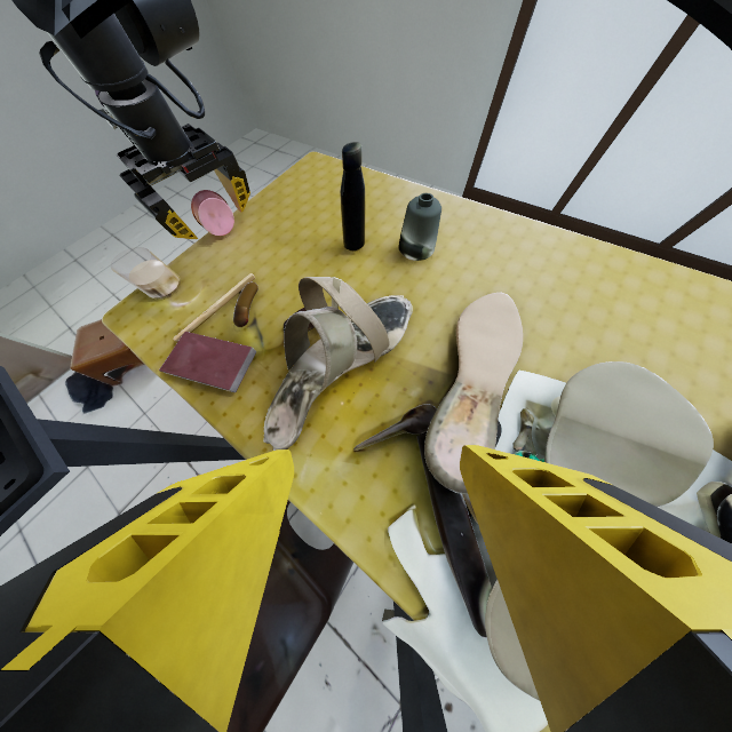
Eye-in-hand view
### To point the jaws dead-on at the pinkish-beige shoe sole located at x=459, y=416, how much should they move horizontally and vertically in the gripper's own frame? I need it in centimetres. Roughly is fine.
The gripper should go 8 centimetres right and 4 centimetres down.

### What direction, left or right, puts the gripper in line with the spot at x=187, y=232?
From what I can see, left.

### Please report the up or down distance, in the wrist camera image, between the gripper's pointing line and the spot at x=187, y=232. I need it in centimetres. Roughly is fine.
Estimate: 13 centimetres up.

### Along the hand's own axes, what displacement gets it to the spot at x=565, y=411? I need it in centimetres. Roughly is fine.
The TCP reaches the spot at x=565, y=411 after a tool-frame translation of 17 centimetres right, 4 centimetres down and 9 centimetres forward.

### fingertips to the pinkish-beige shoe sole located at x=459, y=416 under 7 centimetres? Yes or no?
no

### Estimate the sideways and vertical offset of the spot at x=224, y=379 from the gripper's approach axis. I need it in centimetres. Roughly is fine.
The in-plane displacement from the gripper axis to the spot at x=224, y=379 amounts to 17 centimetres left and 4 centimetres down.

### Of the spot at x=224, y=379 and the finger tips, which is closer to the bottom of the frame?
The finger tips are nearer the bottom of the frame than the spot at x=224, y=379.

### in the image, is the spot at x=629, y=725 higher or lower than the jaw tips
In the image, the spot at x=629, y=725 appears lower than the jaw tips.

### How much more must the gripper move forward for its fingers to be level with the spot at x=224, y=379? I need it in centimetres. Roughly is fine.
15 centimetres or so.

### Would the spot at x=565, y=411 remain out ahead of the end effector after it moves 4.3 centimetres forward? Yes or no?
yes

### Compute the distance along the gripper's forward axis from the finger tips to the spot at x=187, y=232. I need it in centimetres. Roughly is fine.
Still 31 centimetres.

